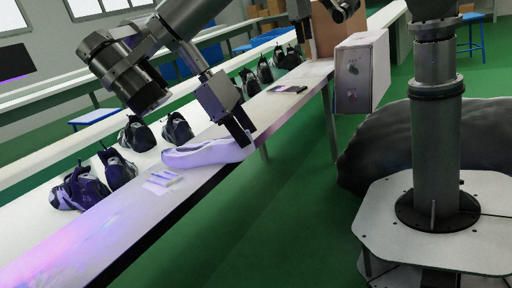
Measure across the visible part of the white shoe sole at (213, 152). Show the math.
True size ≈ 24.4 cm
Endpoints: (164, 164), (254, 143)
Size in pixels = √((254 − 164)² + (164 − 143)²) = 92 px
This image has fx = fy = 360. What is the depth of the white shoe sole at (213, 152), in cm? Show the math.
Depth = focal length × true size ÷ size in pixels = 360 × 24.4 ÷ 92 = 95.5 cm
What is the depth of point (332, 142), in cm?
221.6
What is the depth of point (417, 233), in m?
1.061
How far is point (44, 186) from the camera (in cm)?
114.7
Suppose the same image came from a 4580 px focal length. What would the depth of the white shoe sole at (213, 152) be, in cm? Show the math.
Depth = focal length × true size ÷ size in pixels = 4580 × 24.4 ÷ 92 = 1214.7 cm
